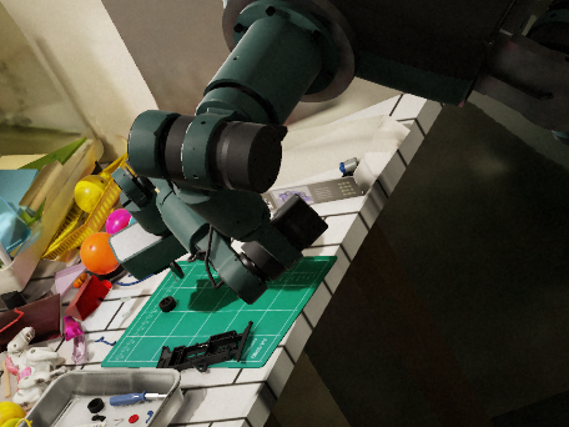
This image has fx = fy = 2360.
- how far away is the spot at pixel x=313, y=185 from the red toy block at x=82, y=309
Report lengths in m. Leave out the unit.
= 0.38
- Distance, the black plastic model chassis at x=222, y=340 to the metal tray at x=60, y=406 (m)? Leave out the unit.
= 0.25
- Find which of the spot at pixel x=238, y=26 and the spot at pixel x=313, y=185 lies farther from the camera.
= spot at pixel x=313, y=185
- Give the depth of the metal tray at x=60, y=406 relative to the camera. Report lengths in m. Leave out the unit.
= 3.25
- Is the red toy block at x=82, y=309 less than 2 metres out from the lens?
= No
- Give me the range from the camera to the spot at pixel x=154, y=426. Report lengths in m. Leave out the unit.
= 3.08
